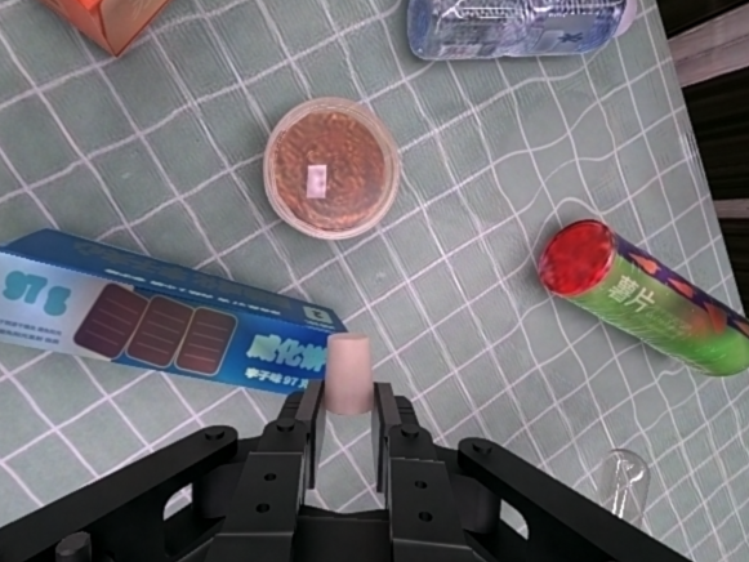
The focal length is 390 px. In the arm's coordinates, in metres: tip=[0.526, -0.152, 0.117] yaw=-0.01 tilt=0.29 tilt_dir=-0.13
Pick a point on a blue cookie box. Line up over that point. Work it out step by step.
Blue cookie box: pixel (255, 342)
Going straight down, the gripper lands at: (304, 331)
Gap right in the image ≈ -0.031 m
Gap up in the image ≈ -0.005 m
Image right, in the arm's axes = (cos(yaw), sin(yaw)) = (cos(-0.01), sin(-0.01)) = (1.000, -0.010)
Image up, in the arm's axes = (-sin(yaw), cos(yaw)) = (0.010, 1.000)
Move = gap right × image right + gap up × image up = -0.031 × (1.000, -0.010) + (-0.005) × (0.010, 1.000) = (-0.031, -0.005) m
New position = tip + move = (0.526, -0.152) + (-0.031, -0.005) = (0.495, -0.157) m
Length of the move = √((-0.031)² + (-0.005)²) = 0.031 m
Already lined up (within 0.02 m)? 0.031 ≥ 0.02, so no
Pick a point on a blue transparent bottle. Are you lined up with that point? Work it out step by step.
Blue transparent bottle: pixel (511, 0)
Going straight down, the gripper lands at: (304, 331)
Gap right in the image ≈ 0.130 m
Gap up in the image ≈ 0.220 m
Image right, in the arm's axes = (cos(yaw), sin(yaw)) = (cos(-0.01), sin(-0.01)) = (1.000, -0.010)
Image up, in the arm's axes = (-sin(yaw), cos(yaw)) = (0.010, 1.000)
Move = gap right × image right + gap up × image up = 0.130 × (1.000, -0.010) + 0.220 × (0.010, 1.000) = (0.132, 0.219) m
New position = tip + move = (0.526, -0.152) + (0.132, 0.219) = (0.658, 0.067) m
Length of the move = √(0.132² + 0.219²) = 0.256 m
Lined up (within 0.02 m)? 0.256 ≥ 0.02, so no
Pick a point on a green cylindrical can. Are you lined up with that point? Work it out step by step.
Green cylindrical can: pixel (578, 261)
Going straight down, the gripper lands at: (304, 331)
Gap right in the image ≈ 0.222 m
Gap up in the image ≈ 0.048 m
Image right, in the arm's axes = (cos(yaw), sin(yaw)) = (cos(-0.01), sin(-0.01)) = (1.000, -0.010)
Image up, in the arm's axes = (-sin(yaw), cos(yaw)) = (0.010, 1.000)
Move = gap right × image right + gap up × image up = 0.222 × (1.000, -0.010) + 0.048 × (0.010, 1.000) = (0.222, 0.046) m
New position = tip + move = (0.526, -0.152) + (0.222, 0.046) = (0.748, -0.106) m
Length of the move = √(0.222² + 0.046²) = 0.227 m
Lined up (within 0.02 m)? 0.227 ≥ 0.02, so no
